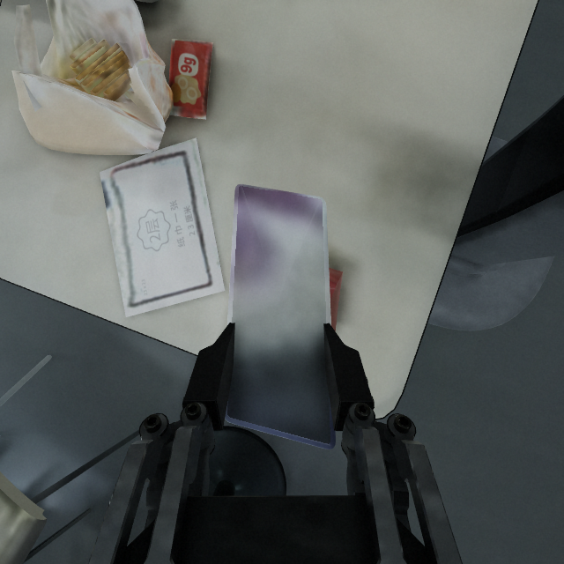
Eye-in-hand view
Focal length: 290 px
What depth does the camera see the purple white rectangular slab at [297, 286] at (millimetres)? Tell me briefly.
The distance from the camera to the purple white rectangular slab at [297, 286] is 158 millimeters.
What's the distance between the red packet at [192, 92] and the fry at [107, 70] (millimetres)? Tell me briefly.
The red packet at [192, 92] and the fry at [107, 70] are 84 millimeters apart.
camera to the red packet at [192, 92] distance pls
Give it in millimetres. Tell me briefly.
In camera coordinates, the red packet at [192, 92] has a depth of 325 millimeters.
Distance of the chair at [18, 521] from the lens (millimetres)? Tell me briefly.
From where the picture was taken, the chair at [18, 521] is about 680 millimeters away.
